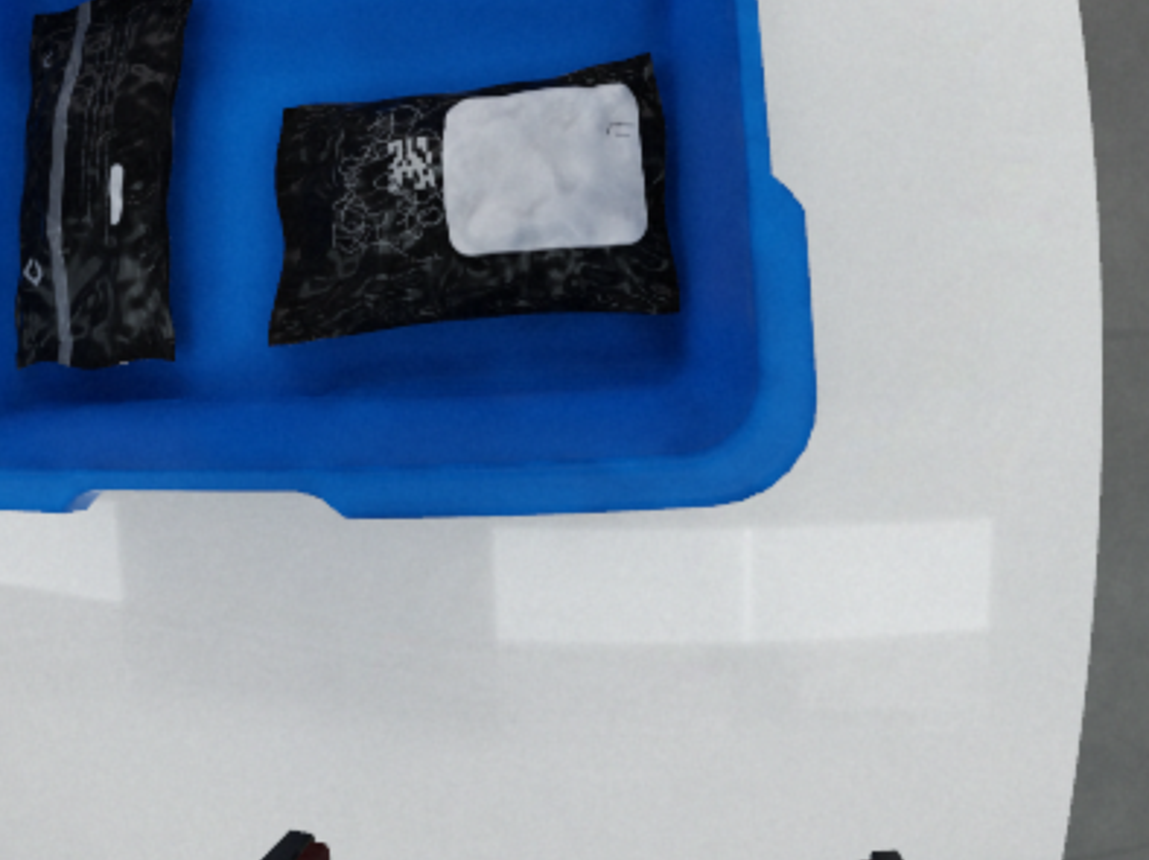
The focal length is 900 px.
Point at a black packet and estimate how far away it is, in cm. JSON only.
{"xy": [590, 199], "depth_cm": 26.5}
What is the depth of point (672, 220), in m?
0.285
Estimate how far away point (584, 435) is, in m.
0.224
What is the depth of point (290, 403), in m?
0.275
